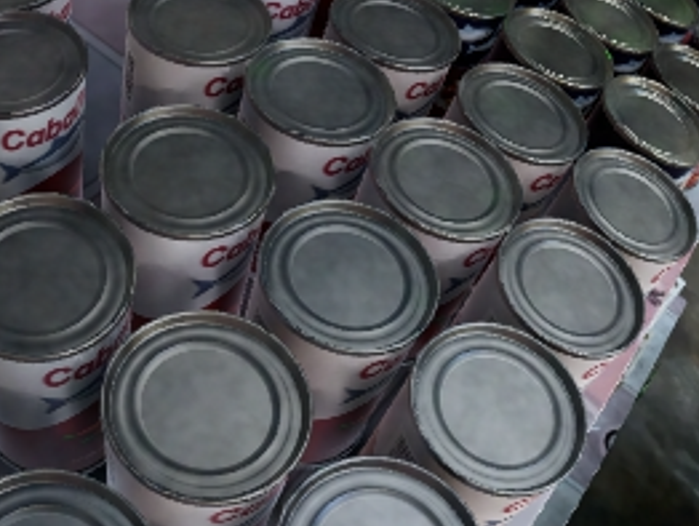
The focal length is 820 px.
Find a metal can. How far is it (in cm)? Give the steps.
Position in the image: (601, 303)
Edges: (491, 264), (637, 337)
Size in pixels = √((637 - 491)² + (337 - 264)²) = 163 px
Real size ≈ 5.5 cm
Distance from the camera = focal length × real size / size in pixels = 820 × 5.5 / 163 = 27.7 cm
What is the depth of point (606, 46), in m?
0.369
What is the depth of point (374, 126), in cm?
28.4
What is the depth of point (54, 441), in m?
0.237
